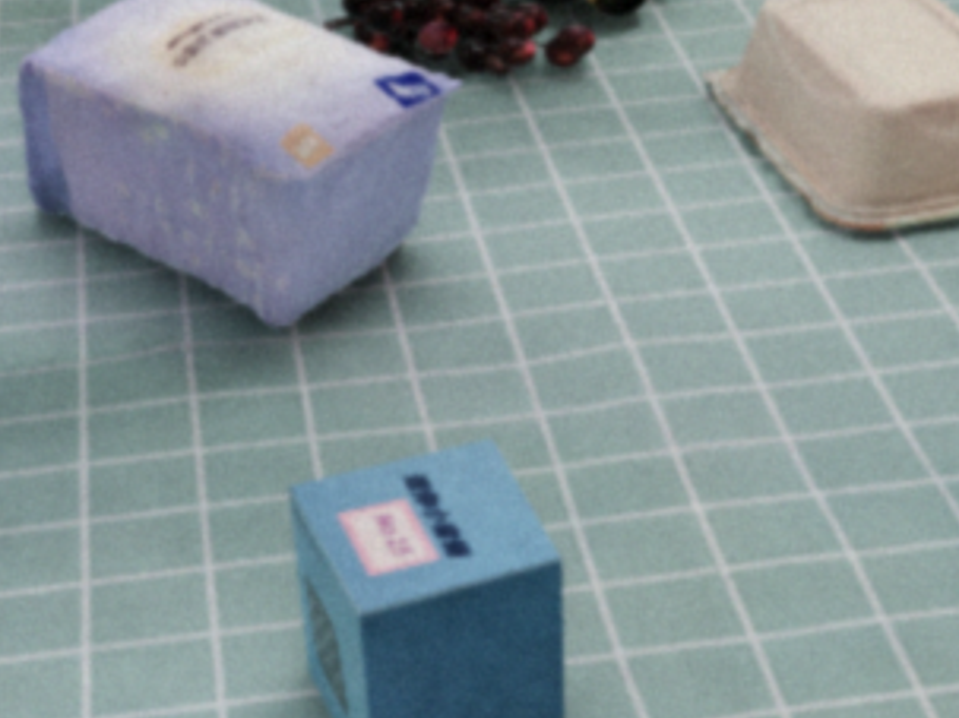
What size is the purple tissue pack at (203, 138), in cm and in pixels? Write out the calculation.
Real span ~ 20.5 cm
Endpoints: (19, 66), (417, 223)
Span in pixels = sqrt((417 - 19)**2 + (223 - 66)**2) = 428 px
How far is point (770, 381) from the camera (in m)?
0.868
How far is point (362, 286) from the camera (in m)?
0.956
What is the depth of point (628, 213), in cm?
99.1
